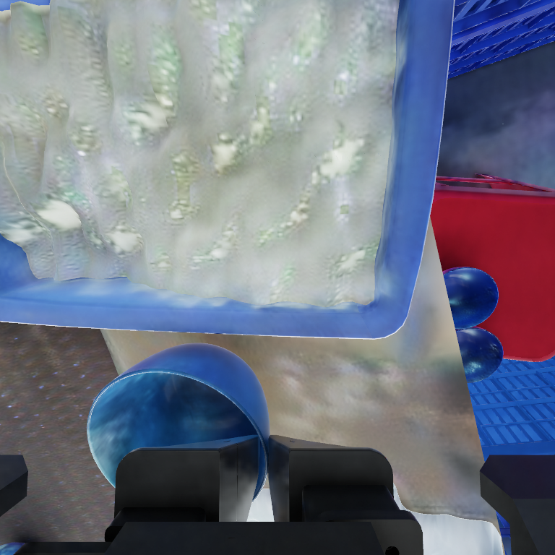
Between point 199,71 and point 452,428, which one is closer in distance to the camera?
point 199,71

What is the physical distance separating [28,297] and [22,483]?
99mm

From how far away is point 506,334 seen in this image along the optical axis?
1.779 feet

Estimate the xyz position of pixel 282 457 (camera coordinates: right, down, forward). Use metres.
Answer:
(0.002, 0.057, 0.097)

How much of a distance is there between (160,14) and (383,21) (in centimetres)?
7.8

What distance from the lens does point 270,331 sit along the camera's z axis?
132 mm

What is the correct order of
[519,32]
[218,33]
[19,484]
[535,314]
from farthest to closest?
[519,32], [535,314], [218,33], [19,484]

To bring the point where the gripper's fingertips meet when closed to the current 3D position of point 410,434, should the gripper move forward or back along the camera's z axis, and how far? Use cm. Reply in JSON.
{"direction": "forward", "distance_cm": 5.8}

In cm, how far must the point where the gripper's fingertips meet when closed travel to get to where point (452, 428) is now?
13.4

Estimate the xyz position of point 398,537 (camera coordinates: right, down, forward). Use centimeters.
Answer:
(2.6, 5.6, 6.7)

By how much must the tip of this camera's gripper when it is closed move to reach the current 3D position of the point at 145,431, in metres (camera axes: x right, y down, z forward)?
(-0.071, 0.007, 0.025)

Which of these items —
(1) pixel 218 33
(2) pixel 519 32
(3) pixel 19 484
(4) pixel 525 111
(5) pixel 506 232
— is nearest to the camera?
(3) pixel 19 484

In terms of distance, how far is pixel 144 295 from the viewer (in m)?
0.147

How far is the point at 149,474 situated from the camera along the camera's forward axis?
8.5 centimetres

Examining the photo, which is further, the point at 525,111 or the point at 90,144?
the point at 525,111

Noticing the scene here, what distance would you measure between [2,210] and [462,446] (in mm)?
298

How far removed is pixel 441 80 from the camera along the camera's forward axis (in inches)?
3.91

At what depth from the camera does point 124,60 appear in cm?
11.5

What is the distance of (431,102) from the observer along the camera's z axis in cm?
10.2

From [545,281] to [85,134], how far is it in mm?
650

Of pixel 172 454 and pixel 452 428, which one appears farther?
pixel 452 428

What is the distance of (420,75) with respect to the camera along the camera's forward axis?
0.100 m

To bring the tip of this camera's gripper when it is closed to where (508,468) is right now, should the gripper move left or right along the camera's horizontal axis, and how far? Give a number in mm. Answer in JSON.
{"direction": "right", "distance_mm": 62}

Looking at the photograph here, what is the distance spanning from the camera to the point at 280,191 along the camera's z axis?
12.7cm

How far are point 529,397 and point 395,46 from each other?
1337 mm

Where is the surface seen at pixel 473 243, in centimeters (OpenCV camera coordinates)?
(32.3, -5.6, 50.5)

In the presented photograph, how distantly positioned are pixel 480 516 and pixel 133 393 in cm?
25.7
